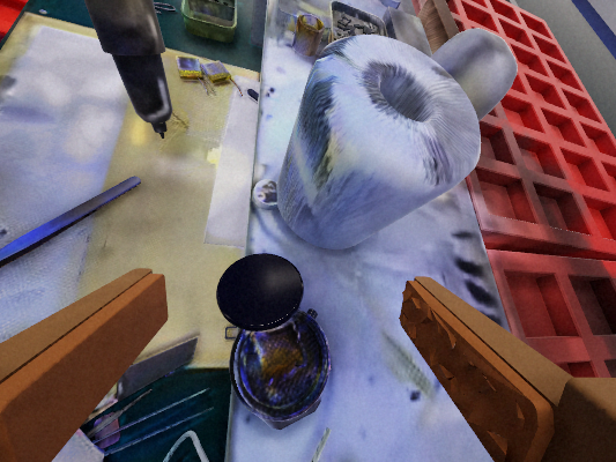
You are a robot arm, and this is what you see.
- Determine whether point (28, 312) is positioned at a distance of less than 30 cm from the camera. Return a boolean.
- True
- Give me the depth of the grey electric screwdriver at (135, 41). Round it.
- Looks like 15 cm.
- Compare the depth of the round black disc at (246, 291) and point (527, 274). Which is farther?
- Point (527, 274) is further.
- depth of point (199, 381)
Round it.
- Estimated at 18 cm.
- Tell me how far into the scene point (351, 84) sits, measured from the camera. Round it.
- The camera is 9 cm from point (351, 84).
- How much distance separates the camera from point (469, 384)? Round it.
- Roughly 4 cm from the viewpoint.
